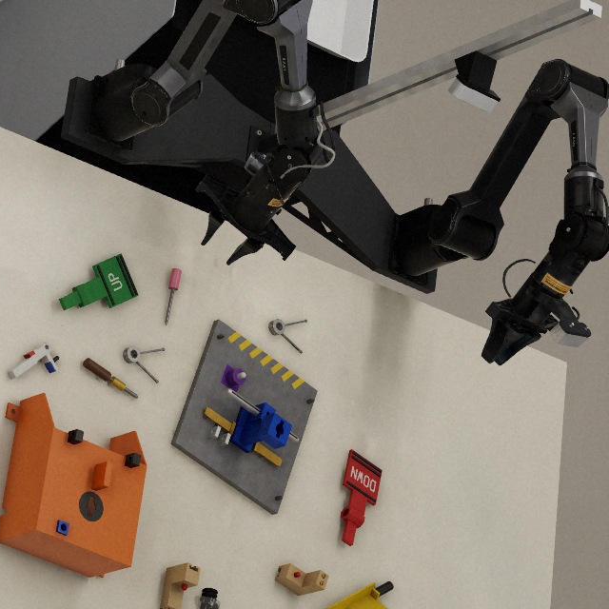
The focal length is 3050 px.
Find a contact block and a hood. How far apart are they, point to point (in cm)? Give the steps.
Contact block: at (317, 578), depth ≈ 443.3 cm
Hood: at (55, 513), depth ≈ 412.1 cm
Offset in the image plane ≈ 39.1 cm
Depth offset = 443.3 - 412.1 = 31.2 cm
Total distance = √(offset in the image plane² + depth offset²) = √(39.1² + 31.2²) = 50.0 cm
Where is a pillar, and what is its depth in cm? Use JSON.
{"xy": [271, 434], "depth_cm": 438.0}
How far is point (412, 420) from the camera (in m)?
4.705
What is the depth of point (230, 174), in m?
4.633
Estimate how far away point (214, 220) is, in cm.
433.8
